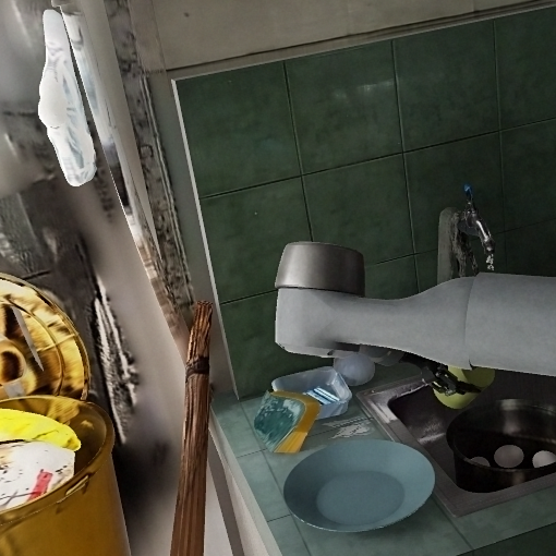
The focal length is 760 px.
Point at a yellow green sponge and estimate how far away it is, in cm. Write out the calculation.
Position in the image: (279, 424)
Opposite edges: (268, 450), (296, 393)
Span in pixels = sqrt((296 - 268)**2 + (450 - 393)**2) = 64 px
Physical span ~ 11.7 cm
Distance = focal length * physical span / span in pixels = 760 * 11.7 / 64 = 138.9 cm
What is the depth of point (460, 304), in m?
0.682
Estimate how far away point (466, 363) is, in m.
0.698
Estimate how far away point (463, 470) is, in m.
1.290
